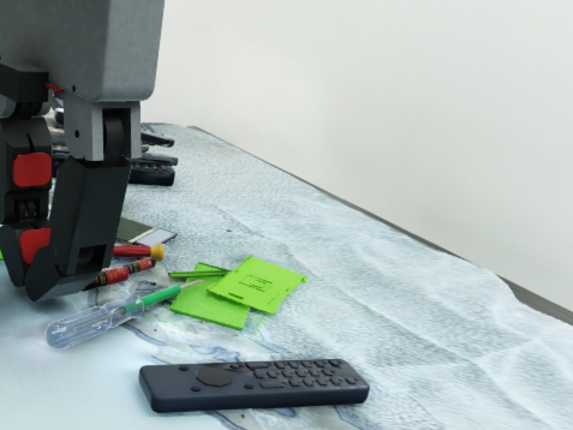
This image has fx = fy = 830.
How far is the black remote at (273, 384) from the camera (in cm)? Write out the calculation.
Actual span ≈ 16.6 cm
Edges: (141, 389), (366, 381)
Apparent span = √((366 - 141)² + (389 - 381)²) = 225 px
Distance from the camera = focal length × actual span / apparent span = 830 × 16.6 / 225 = 61.2 cm
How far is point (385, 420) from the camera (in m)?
0.587
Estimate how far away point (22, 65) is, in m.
0.607
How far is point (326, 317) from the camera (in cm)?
74.2
